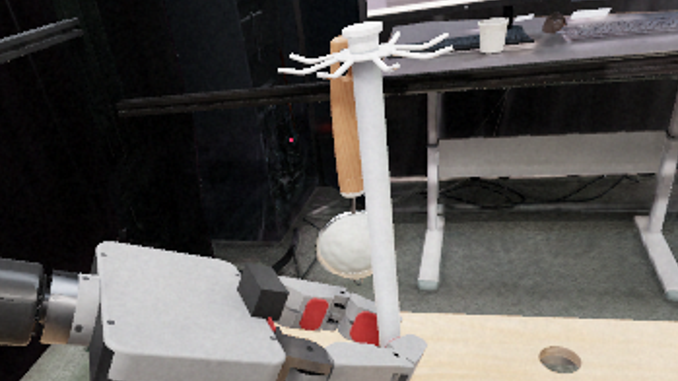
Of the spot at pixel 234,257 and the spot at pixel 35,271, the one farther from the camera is the spot at pixel 234,257.
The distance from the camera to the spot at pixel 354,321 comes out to 461 mm.
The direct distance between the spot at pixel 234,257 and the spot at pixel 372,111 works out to 1879 mm.
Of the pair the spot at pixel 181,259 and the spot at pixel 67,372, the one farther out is the spot at pixel 67,372.
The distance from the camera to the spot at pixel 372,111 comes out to 358 mm.
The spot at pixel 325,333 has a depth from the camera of 777 mm.
